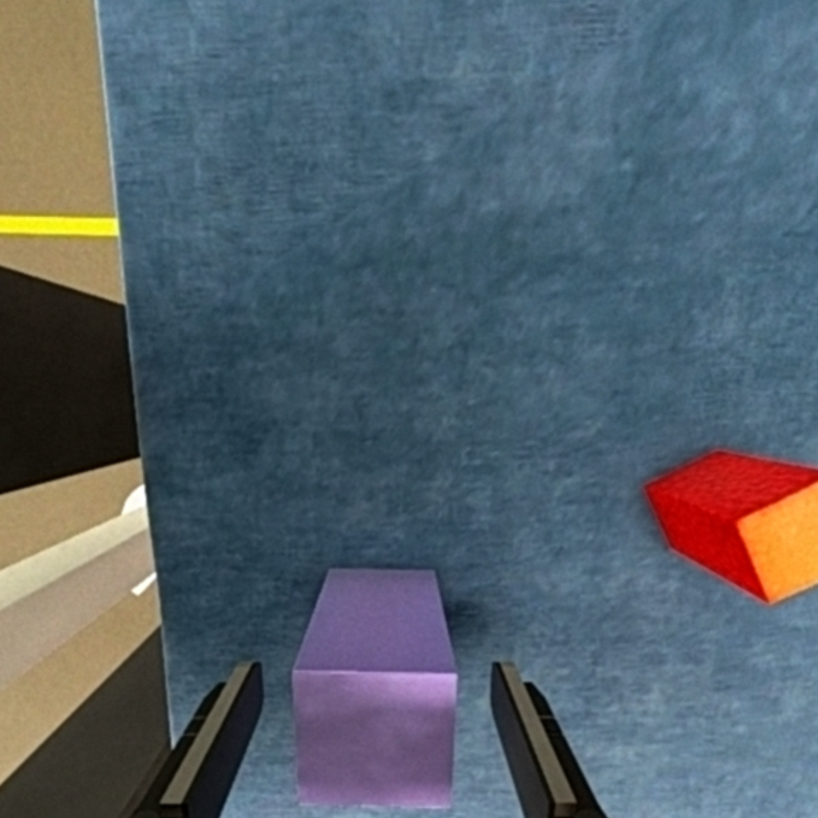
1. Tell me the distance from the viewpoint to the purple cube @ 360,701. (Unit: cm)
~8.5 cm.
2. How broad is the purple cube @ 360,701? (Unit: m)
~0.049 m.
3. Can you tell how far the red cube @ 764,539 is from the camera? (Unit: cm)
~9.3 cm.
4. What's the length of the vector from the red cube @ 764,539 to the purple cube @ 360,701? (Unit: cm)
~14.1 cm.
